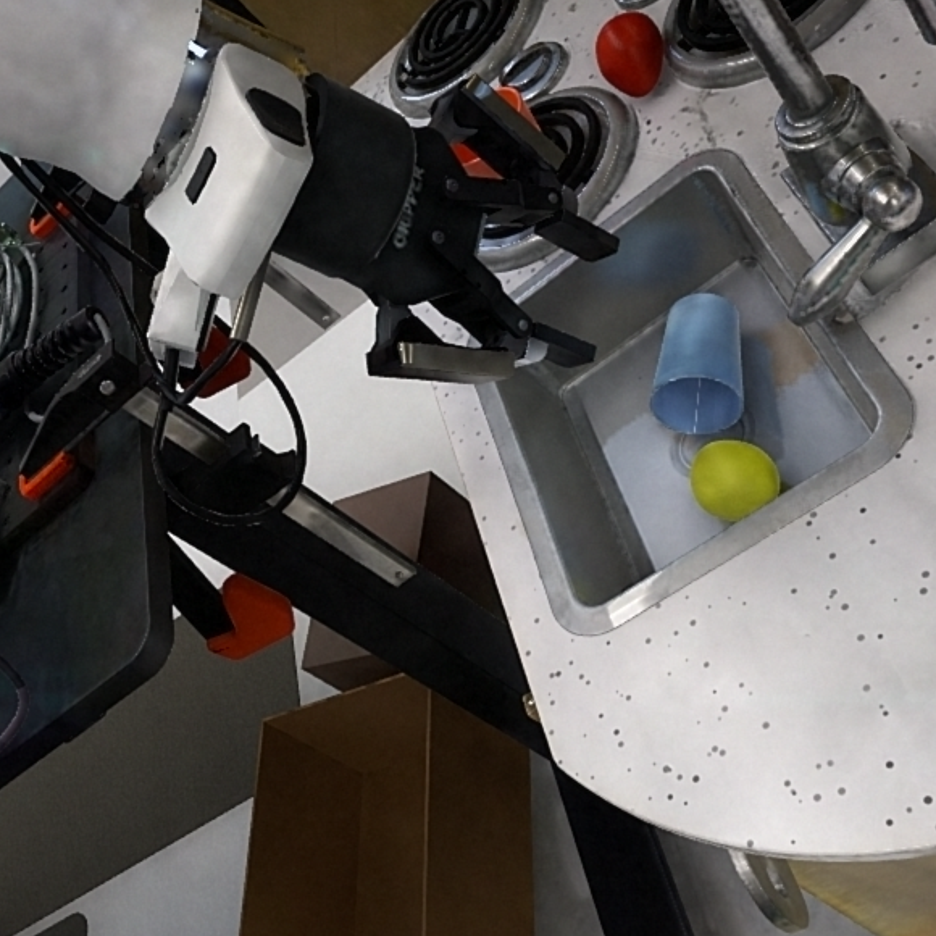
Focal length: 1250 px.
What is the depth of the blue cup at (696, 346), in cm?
69.2
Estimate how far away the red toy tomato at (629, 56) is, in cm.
70.6
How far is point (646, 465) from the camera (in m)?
0.703
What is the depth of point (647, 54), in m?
0.731
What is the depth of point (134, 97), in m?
0.458
